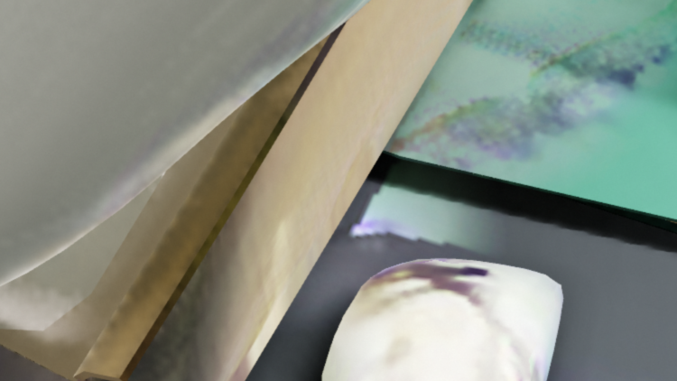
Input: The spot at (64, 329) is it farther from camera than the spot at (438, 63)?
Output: No.
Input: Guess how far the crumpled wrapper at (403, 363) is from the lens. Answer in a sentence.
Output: The crumpled wrapper at (403, 363) is at a depth of 82.1 centimetres.
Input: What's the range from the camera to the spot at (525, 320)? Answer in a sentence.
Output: Relative to the camera, the spot at (525, 320) sits at a depth of 83.7 centimetres.
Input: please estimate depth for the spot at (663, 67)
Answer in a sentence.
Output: In camera coordinates, the spot at (663, 67) has a depth of 91.7 centimetres.
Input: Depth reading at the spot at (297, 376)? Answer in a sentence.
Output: The spot at (297, 376) has a depth from the camera of 87.1 centimetres.
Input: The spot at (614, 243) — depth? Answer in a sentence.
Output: The depth at the spot at (614, 243) is 89.7 centimetres.
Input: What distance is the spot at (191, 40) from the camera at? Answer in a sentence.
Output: In this image, the depth of the spot at (191, 40) is roughly 57.2 centimetres.
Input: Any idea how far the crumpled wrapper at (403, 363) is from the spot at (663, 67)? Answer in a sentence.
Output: The actual distance between the crumpled wrapper at (403, 363) and the spot at (663, 67) is close to 18.9 centimetres.
